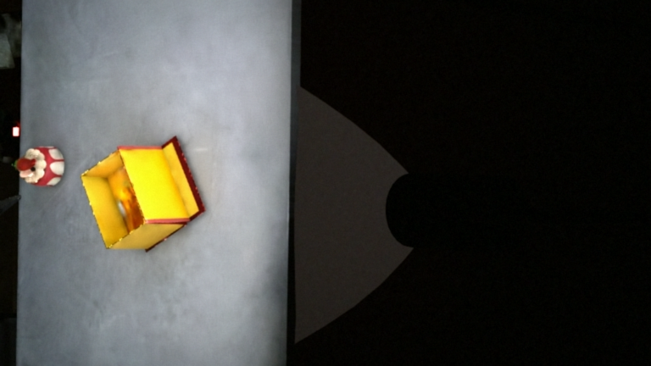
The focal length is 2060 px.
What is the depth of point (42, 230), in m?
3.517
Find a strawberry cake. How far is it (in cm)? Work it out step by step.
Pixel: (48, 169)
Edges: (25, 180), (60, 152)
Span in the image = √((60 - 25)² + (180 - 152)²) = 45 px
True span ≈ 7.6 cm
Distance from the camera = focal length × true span / span in the image = 2060 × 7.6 / 45 = 347.9 cm
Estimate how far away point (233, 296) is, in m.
3.253
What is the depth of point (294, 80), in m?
3.204
